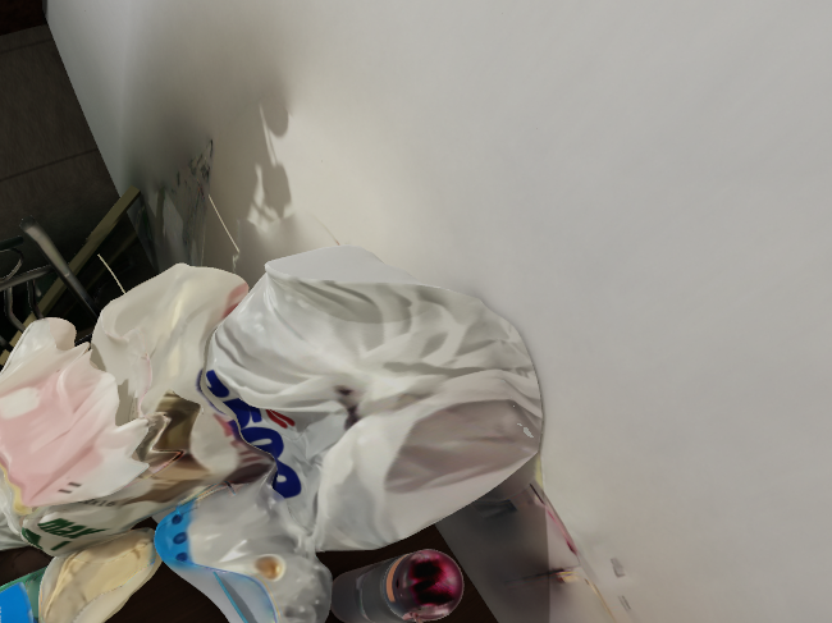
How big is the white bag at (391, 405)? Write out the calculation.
Real size ~ 30.3 cm
Edge pixels: (294, 254), (458, 509)
Apparent size = sqrt((458 - 294)**2 + (509 - 254)**2) = 303 px
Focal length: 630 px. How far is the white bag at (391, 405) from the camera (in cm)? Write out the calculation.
Depth = focal length * real size / apparent size = 630 * 30.3 / 303 = 63.0 cm
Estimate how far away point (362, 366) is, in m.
0.621
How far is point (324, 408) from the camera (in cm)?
61.3
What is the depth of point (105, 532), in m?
0.625
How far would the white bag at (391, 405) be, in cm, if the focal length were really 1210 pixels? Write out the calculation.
Depth = focal length * real size / apparent size = 1210 * 30.3 / 303 = 121.0 cm
